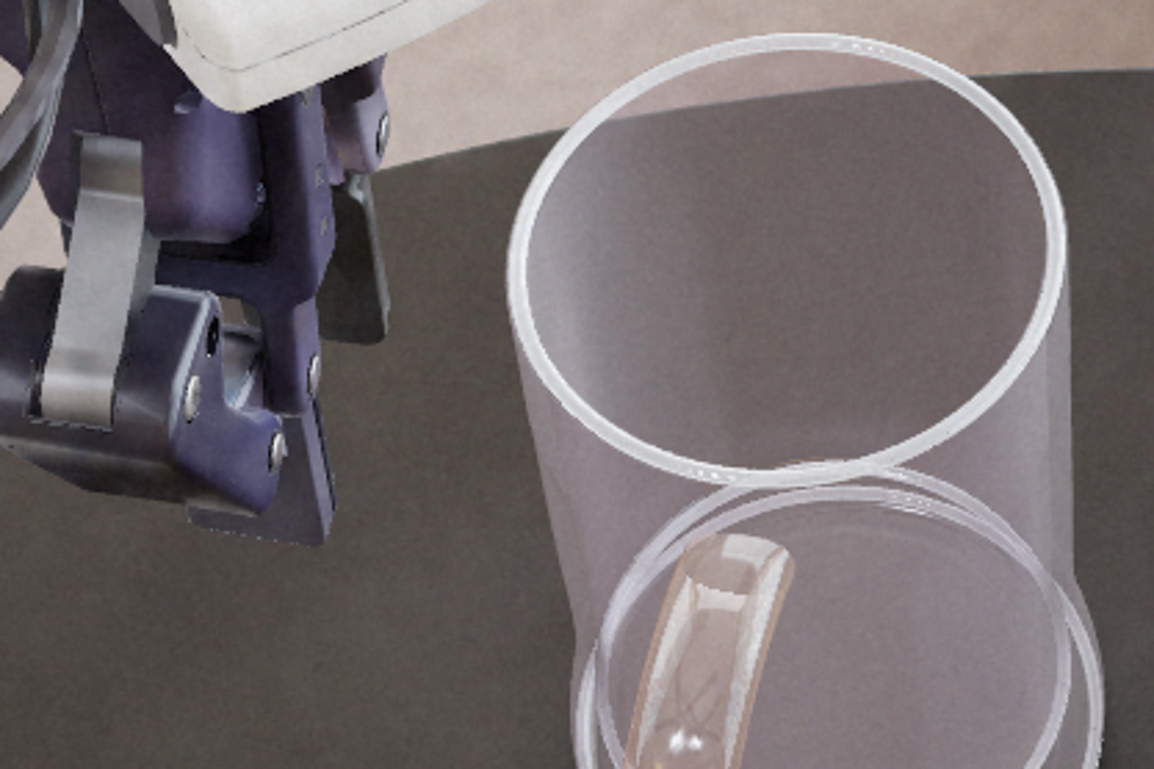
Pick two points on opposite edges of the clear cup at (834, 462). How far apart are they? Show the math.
Real size ~ 8.6 cm
Endpoints: (542, 486), (1070, 443)
Size in pixels = sqrt((1070 - 542)**2 + (486 - 443)**2) = 530 px
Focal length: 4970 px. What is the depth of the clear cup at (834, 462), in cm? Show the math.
Distance from the camera = focal length * real size / size in pixels = 4970 * 8.6 / 530 = 80.6 cm
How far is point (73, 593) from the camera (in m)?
0.938
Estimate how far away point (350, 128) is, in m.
0.694
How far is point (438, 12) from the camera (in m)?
0.531
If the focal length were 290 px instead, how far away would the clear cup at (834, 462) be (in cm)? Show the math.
Distance from the camera = focal length * real size / size in pixels = 290 * 8.6 / 530 = 4.7 cm
